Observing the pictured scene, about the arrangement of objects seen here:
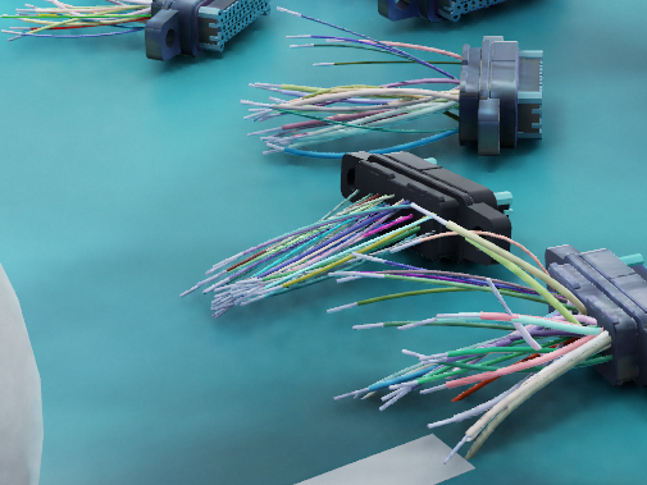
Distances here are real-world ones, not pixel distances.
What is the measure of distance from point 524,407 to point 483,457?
0.03 meters

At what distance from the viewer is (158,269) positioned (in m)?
1.04

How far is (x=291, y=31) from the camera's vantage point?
1.26 m

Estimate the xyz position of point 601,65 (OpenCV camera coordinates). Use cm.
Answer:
(11.2, -7.1, 118.2)

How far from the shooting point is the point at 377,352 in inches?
37.63

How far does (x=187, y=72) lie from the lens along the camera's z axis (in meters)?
1.23

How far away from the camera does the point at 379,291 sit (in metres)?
1.00

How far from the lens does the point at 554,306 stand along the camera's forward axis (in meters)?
0.91

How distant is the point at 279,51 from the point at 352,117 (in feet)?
0.44

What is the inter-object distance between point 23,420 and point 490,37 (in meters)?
0.55

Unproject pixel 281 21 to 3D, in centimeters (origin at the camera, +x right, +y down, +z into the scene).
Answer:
(-1.8, -9.7, 127.6)

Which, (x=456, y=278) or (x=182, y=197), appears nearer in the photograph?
(x=456, y=278)

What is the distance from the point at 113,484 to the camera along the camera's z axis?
2.917ft

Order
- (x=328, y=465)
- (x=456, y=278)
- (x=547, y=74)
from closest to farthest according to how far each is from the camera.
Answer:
(x=328, y=465)
(x=456, y=278)
(x=547, y=74)

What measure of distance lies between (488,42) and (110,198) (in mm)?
162

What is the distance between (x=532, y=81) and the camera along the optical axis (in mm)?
1117

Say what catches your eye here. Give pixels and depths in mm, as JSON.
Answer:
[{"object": "electrical connector", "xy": [221, 12], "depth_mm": 1232}, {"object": "black wired connector", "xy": [386, 188], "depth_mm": 1025}]

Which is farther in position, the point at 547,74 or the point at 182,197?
the point at 547,74
